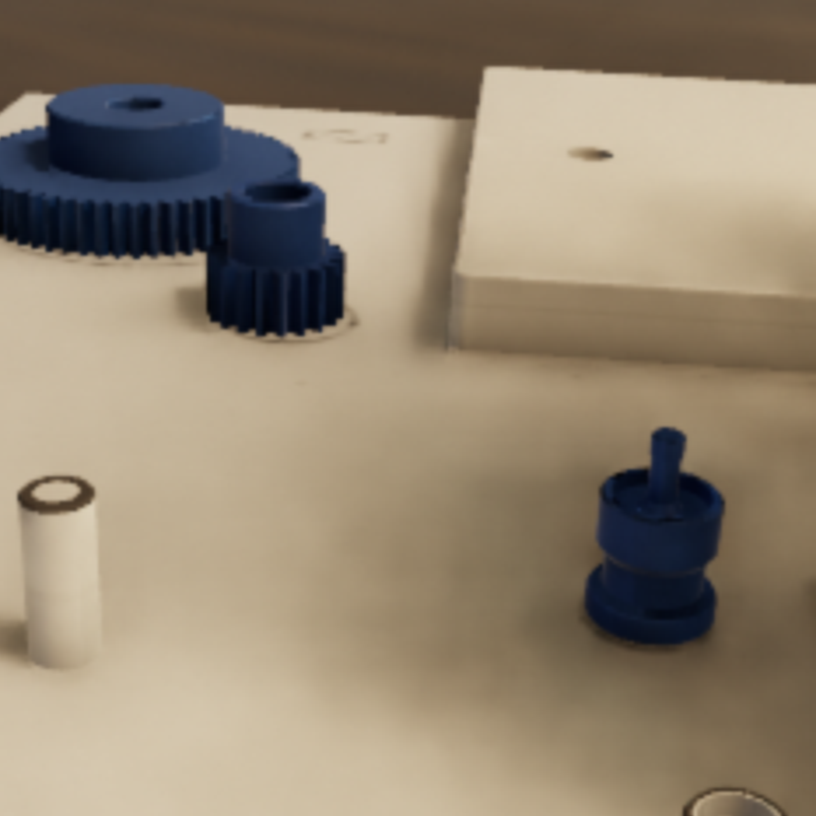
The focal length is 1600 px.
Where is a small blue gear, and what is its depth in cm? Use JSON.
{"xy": [292, 250], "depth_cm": 25.1}
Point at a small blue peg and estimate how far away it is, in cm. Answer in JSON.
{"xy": [663, 516], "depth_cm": 17.3}
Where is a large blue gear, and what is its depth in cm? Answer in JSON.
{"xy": [61, 173], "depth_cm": 29.5}
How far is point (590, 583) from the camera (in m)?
0.180
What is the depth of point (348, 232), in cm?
30.3
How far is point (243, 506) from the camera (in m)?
0.201
